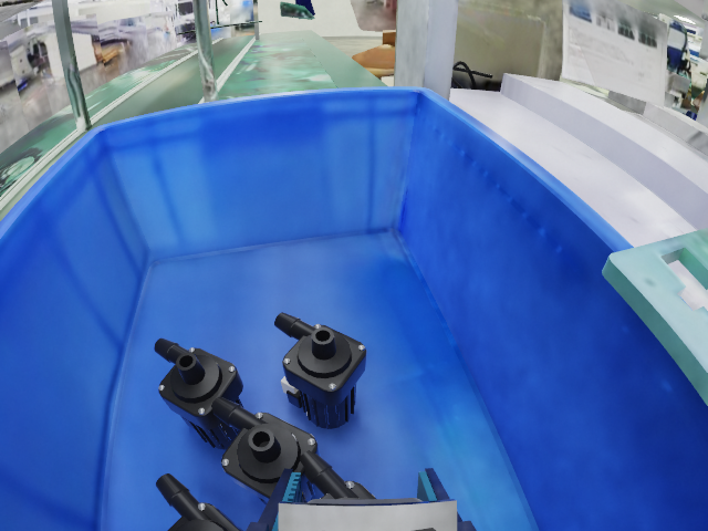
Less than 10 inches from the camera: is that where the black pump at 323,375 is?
yep
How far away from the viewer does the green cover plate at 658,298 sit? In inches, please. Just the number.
4.1
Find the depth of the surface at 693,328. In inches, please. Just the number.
3.6
